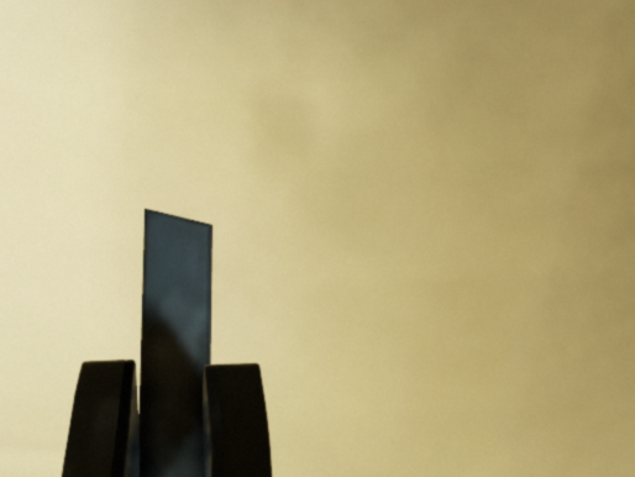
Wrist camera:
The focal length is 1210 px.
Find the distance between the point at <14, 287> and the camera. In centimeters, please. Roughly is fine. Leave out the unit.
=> 25
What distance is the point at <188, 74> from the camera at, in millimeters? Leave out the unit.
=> 221
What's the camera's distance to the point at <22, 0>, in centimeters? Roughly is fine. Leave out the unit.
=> 21
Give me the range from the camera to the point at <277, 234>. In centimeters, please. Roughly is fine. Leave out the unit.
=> 24
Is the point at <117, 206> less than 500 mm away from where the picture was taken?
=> Yes.
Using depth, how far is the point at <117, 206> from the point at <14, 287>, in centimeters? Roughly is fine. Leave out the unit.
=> 3
